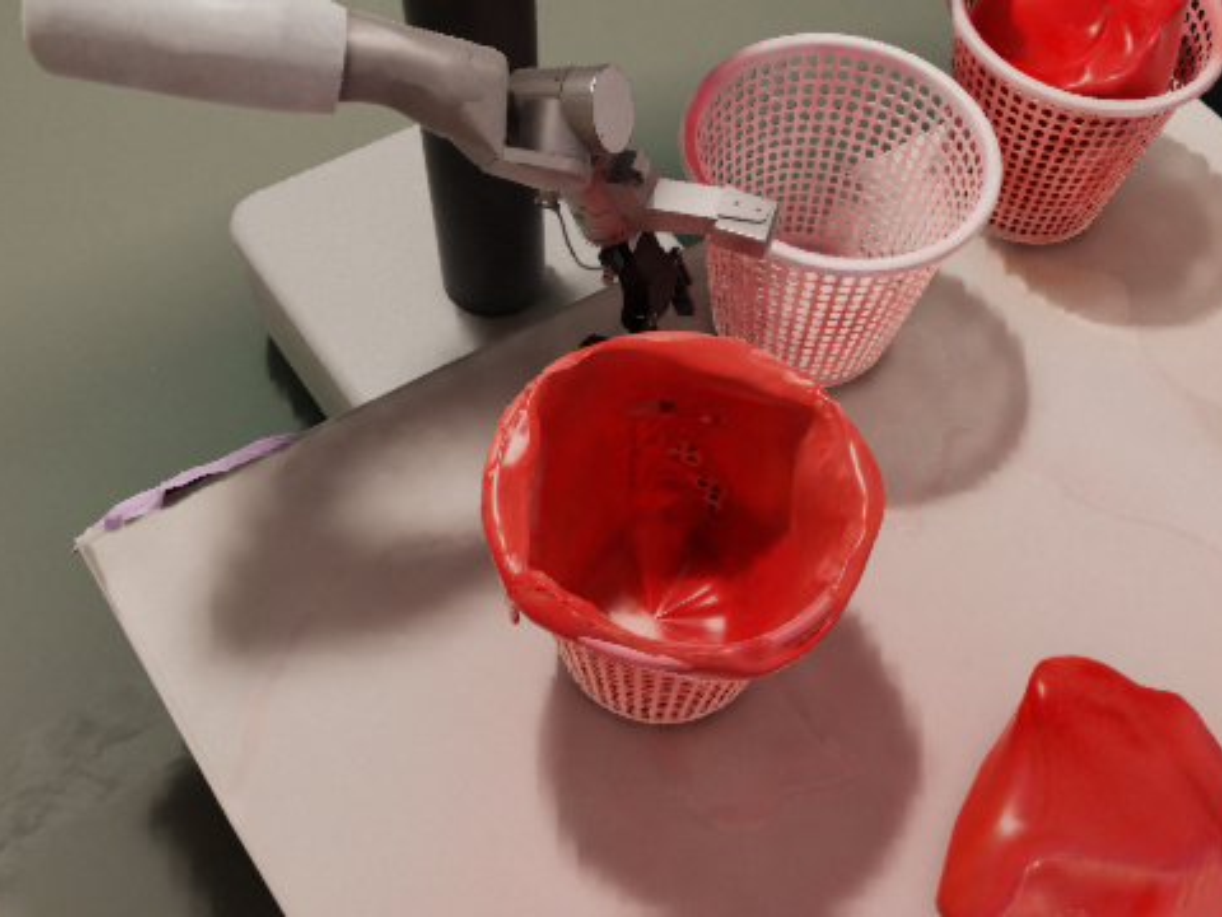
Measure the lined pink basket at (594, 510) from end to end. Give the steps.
Physical size: about 30.3 cm
Edge pixels: (538, 377), (810, 649)
Size in pixels = sqrt((810 - 538)^2 + (649 - 377)^2) = 385 px
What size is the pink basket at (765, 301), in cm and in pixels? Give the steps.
Physical size: about 32.4 cm
Edge pixels: (713, 313), (919, 58)
Size in pixels = sqrt((919 - 713)^2 + (313 - 58)^2) = 328 px
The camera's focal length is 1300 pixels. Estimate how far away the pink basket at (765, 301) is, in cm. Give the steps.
Distance = focal length * physical size / size in pixels = 1300 * 32.4 / 328 = 128.4 cm
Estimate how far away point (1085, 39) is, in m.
1.356
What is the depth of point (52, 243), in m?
1.918
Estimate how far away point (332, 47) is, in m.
0.885
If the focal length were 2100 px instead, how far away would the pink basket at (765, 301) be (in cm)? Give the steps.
Distance = focal length * physical size / size in pixels = 2100 * 32.4 / 328 = 207.4 cm
